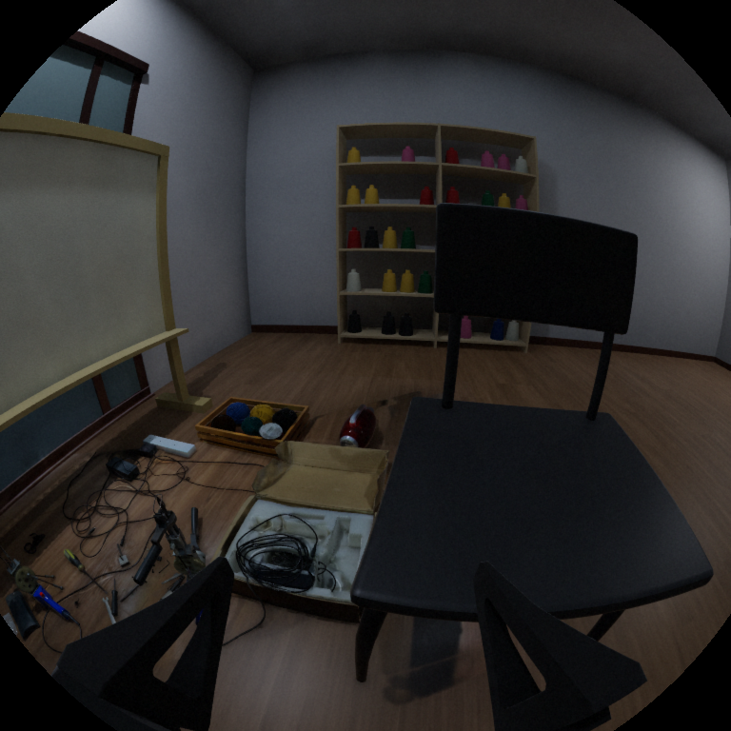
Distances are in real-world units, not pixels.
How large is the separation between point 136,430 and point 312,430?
0.93 m

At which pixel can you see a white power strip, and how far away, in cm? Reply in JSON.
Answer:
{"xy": [179, 446], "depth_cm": 108.8}

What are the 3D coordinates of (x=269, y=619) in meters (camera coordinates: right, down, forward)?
(-0.224, 0.593, 0.513)

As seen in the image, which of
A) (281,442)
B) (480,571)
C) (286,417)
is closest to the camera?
(480,571)

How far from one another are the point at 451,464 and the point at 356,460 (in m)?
0.73

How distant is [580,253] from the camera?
0.39 m

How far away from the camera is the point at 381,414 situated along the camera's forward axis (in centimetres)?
146.1

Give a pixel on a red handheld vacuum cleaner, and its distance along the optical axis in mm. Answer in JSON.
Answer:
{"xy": [365, 416], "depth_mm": 1184}

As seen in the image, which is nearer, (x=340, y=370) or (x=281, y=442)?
(x=281, y=442)

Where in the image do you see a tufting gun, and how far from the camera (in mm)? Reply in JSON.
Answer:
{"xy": [187, 561], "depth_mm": 514}

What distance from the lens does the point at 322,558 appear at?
2.127 feet

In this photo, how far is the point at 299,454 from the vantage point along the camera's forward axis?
43.27 inches

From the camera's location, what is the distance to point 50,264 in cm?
60.4

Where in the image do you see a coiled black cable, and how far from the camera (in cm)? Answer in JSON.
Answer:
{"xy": [314, 550], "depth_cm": 63.8}

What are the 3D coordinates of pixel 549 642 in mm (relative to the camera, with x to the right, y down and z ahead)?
(48, 73, 45)

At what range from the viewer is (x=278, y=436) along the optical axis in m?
1.11

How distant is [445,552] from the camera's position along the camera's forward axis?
10.11 inches

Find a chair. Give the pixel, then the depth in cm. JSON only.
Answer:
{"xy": [543, 469], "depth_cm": 36.1}

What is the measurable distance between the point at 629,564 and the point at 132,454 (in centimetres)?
158.0

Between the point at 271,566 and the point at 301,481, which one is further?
the point at 301,481

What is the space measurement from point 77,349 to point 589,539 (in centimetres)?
146.1

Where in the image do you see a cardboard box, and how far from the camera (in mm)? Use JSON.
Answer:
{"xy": [355, 487], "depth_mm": 908}

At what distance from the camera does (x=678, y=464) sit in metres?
0.84
